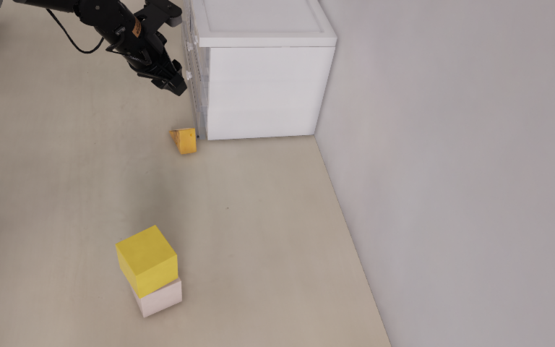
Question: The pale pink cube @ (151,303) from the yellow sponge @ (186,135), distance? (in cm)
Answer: ~35.1 cm

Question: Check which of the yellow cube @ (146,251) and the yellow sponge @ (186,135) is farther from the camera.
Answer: The yellow sponge

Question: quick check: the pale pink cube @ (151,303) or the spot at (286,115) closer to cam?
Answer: The pale pink cube @ (151,303)

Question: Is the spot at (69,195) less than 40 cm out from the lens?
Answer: No

